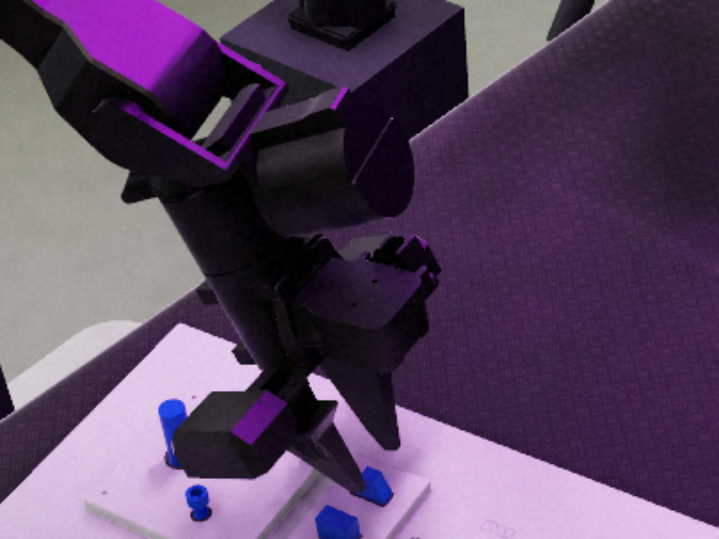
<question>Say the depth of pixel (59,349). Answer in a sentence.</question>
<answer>Seen from the camera, pixel (59,349) lies at a depth of 193cm.</answer>
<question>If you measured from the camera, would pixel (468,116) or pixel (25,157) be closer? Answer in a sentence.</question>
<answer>Of pixel (468,116) and pixel (25,157), the camera is closer to pixel (468,116).</answer>
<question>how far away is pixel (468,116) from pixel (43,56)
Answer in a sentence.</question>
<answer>Going straight from pixel (43,56) to pixel (468,116) covers 49cm.</answer>
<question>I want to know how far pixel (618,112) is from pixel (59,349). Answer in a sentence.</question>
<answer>The distance of pixel (618,112) from pixel (59,349) is about 85cm.</answer>
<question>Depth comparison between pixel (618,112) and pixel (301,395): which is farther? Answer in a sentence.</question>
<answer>Between pixel (618,112) and pixel (301,395), the object deeper in the scene is pixel (618,112).</answer>
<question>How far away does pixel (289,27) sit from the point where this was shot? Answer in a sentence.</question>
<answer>The range from the camera to pixel (289,27) is 142cm.</answer>
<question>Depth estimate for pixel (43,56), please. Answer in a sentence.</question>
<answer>As far as I can tell, pixel (43,56) is 87cm from the camera.</answer>
